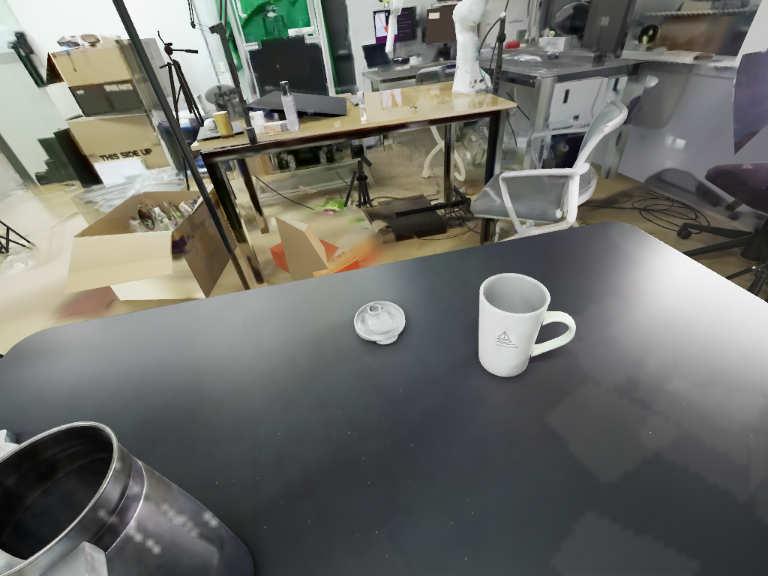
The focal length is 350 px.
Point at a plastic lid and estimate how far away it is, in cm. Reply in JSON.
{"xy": [374, 316], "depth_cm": 59.9}
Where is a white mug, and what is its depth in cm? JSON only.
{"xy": [521, 295], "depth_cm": 48.1}
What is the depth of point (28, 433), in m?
0.492
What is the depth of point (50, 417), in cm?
51.1
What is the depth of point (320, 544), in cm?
35.3
